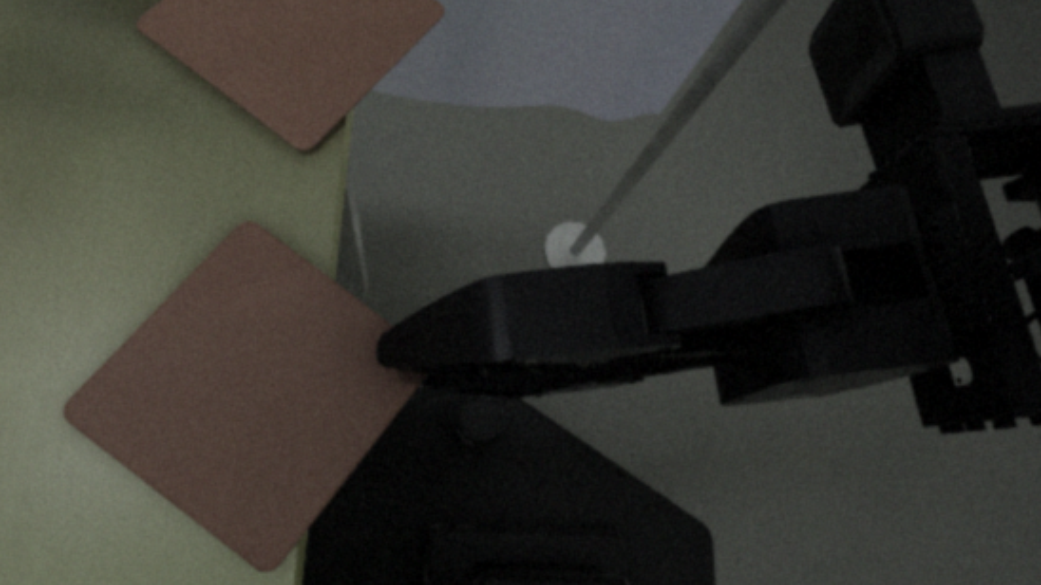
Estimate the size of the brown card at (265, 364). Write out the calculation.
True size ≈ 9.9 cm
Endpoints: (163, 496), (333, 279)
Size in pixels = sqrt((333 - 163)^2 + (496 - 279)^2) = 276 px
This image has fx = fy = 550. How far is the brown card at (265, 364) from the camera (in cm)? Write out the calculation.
Depth = focal length * true size / size in pixels = 550 * 9.9 / 276 = 19.7 cm
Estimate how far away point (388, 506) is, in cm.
62.7
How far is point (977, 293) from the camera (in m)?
0.169
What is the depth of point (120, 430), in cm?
19.9
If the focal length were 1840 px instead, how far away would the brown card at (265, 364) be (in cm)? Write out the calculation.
Depth = focal length * true size / size in pixels = 1840 * 9.9 / 276 = 66.0 cm
